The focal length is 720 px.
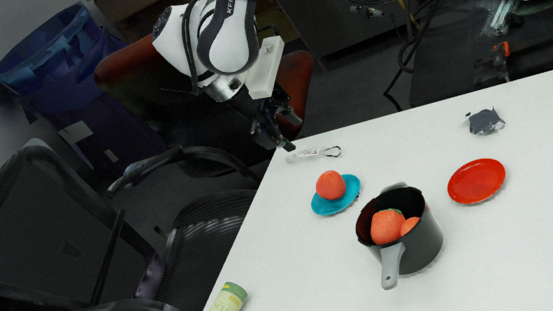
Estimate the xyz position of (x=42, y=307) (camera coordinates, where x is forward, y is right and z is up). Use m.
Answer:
(2.872, -0.924, -0.599)

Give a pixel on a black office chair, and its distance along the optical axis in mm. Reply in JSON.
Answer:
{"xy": [38, 256], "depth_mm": 1809}

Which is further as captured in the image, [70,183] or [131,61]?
[131,61]

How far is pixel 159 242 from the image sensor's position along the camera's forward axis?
315.4 cm

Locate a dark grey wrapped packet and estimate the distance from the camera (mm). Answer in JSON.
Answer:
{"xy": [483, 122], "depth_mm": 1201}

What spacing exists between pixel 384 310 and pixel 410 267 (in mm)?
73

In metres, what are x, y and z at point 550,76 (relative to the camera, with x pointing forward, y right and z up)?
(1.211, 0.467, 0.135)

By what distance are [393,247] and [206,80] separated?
47.5cm

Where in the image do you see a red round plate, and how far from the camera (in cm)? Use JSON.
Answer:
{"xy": [484, 180], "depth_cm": 110.6}

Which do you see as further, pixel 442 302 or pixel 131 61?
pixel 131 61

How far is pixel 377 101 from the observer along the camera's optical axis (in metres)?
3.01

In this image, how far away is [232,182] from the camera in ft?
10.47

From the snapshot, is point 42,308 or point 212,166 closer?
point 212,166

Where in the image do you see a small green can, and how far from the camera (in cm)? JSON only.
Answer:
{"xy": [230, 298], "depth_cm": 118.9}

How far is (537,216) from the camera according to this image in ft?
3.27

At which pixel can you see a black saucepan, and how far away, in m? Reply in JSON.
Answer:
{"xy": [411, 256], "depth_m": 1.019}

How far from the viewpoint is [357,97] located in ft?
10.27

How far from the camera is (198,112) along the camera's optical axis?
227.7cm

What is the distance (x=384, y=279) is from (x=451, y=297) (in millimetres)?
98

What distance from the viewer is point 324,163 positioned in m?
1.41

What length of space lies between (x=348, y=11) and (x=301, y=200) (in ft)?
6.54

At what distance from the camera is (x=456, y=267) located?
1011mm
